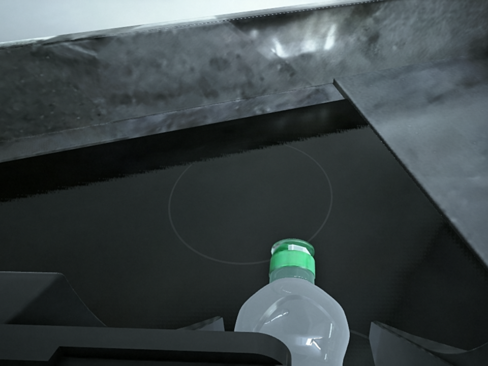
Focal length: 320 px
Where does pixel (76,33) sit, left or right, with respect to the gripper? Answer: Left
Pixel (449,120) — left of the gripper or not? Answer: Nope
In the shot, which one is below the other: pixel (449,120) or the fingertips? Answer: The fingertips
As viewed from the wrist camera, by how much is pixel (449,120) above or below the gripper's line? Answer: Up 3.6 centimetres
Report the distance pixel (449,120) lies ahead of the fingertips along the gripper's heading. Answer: 25.8 centimetres
